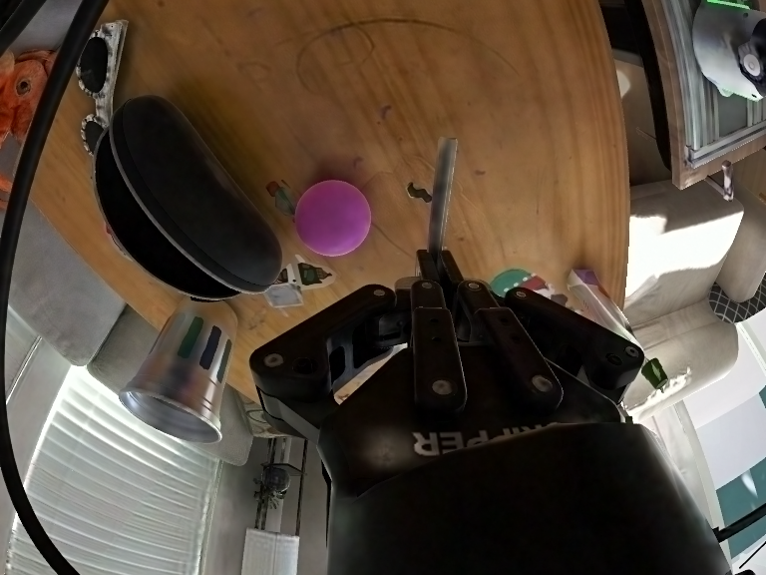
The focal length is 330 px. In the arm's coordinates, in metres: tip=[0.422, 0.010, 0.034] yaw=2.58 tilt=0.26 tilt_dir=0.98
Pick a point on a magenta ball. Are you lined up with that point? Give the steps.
Magenta ball: pixel (328, 229)
Spot straight below the gripper: (418, 196)
Gap right in the picture ≈ -0.057 m
Gap up in the picture ≈ 0.003 m
Picture right, in the arm's axes = (cos(yaw), sin(yaw)) = (cos(2.58), sin(2.58)) = (-0.846, 0.533)
Picture up, in the arm's axes = (-sin(yaw), cos(yaw)) = (-0.533, -0.846)
Move = gap right × picture right + gap up × picture up = -0.057 × (-0.846, 0.533) + 0.003 × (-0.533, -0.846) = (0.047, -0.033) m
New position = tip + move = (0.422, 0.010) + (0.047, -0.033) = (0.469, -0.023) m
Distance to move = √(0.047² + (-0.033)²) = 0.057 m
Lined up (within 0.02 m)? 0.057 ≥ 0.02, so no
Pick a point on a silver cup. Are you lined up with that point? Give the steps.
Silver cup: pixel (189, 343)
Spot straight below the gripper: (418, 196)
Gap right in the picture ≈ -0.184 m
Gap up in the picture ≈ -0.096 m
Picture right, in the arm's axes = (cos(yaw), sin(yaw)) = (cos(2.58), sin(2.58)) = (-0.846, 0.533)
Picture up, in the arm's axes = (-sin(yaw), cos(yaw)) = (-0.533, -0.846)
Move = gap right × picture right + gap up × picture up = -0.184 × (-0.846, 0.533) + (-0.096) × (-0.533, -0.846) = (0.207, -0.017) m
New position = tip + move = (0.422, 0.010) + (0.207, -0.017) = (0.629, -0.007) m
Distance to move = √(0.207² + (-0.017)²) = 0.208 m
Lined up (within 0.02 m)? 0.208 ≥ 0.02, so no
